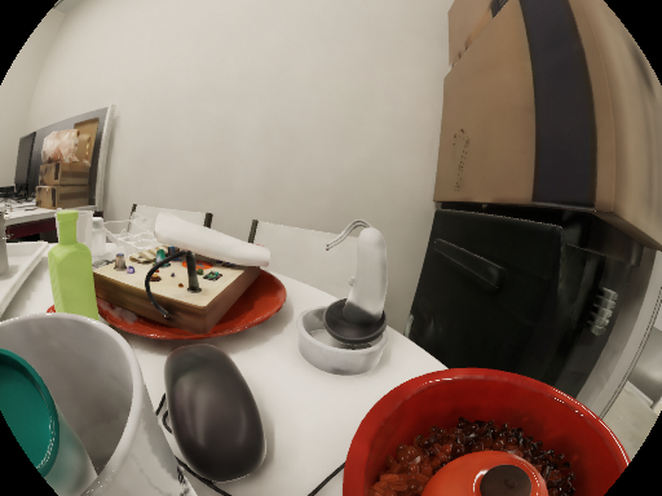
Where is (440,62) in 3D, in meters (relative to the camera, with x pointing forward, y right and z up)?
(0.805, 0.463, 0.786)

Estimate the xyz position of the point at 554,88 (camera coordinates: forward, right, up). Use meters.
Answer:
(0.249, 0.378, 0.271)

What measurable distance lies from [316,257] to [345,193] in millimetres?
282

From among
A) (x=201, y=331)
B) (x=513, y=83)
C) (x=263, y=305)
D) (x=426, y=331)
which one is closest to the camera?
(x=201, y=331)

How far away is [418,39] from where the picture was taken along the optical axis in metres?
0.79

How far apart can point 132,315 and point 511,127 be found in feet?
2.33

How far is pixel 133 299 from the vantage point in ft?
0.61

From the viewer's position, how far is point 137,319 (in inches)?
7.98

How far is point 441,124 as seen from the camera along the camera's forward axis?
33.43 inches

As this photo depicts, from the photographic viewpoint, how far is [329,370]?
203mm

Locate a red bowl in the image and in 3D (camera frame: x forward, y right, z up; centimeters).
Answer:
(383, 423), at (9.6, 2.4, -8.1)

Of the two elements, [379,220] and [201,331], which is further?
[379,220]

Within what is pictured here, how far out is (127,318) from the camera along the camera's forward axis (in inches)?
7.60

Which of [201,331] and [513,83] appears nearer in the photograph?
[201,331]

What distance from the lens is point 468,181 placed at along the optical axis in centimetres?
61.5

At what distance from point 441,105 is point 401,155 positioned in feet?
0.95

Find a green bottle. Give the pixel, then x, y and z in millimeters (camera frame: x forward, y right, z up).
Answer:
[73, 255], at (131, -212, -6)

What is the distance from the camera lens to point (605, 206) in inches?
7.12

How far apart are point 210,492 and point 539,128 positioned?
59.8 centimetres
